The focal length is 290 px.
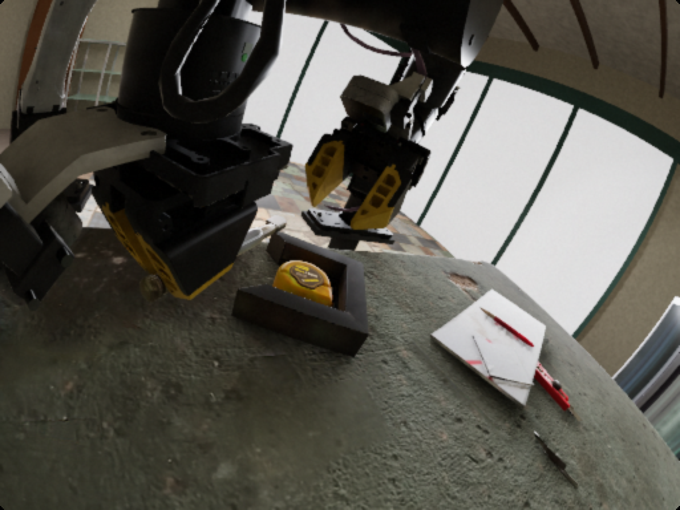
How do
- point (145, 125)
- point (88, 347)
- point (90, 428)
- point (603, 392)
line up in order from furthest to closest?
point (603, 392) → point (88, 347) → point (90, 428) → point (145, 125)

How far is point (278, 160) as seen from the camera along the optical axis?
104 millimetres

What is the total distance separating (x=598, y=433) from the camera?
0.298m

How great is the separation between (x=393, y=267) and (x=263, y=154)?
0.450 metres

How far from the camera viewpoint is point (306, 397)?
0.232 m

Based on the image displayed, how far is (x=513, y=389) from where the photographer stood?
1.031ft

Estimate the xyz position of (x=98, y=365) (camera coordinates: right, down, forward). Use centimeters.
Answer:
(-19.0, 8.7, 16.1)

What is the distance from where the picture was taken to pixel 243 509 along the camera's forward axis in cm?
12.9

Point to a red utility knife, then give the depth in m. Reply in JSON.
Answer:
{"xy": [545, 381], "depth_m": 0.369}

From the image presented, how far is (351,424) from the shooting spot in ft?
0.733

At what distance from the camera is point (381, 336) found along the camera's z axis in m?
0.347

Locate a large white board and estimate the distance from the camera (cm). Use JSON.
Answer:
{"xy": [464, 347], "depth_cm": 37.7}

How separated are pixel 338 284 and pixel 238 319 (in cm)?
14.8

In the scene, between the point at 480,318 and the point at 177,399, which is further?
the point at 480,318

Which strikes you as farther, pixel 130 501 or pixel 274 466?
pixel 274 466

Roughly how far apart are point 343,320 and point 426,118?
0.244 metres

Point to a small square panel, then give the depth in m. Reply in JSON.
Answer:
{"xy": [500, 368], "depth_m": 0.347}

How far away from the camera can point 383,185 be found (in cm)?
25.2

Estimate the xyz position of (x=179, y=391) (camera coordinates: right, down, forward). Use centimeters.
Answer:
(-12.4, 10.5, 18.5)

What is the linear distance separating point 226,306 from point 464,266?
0.628m
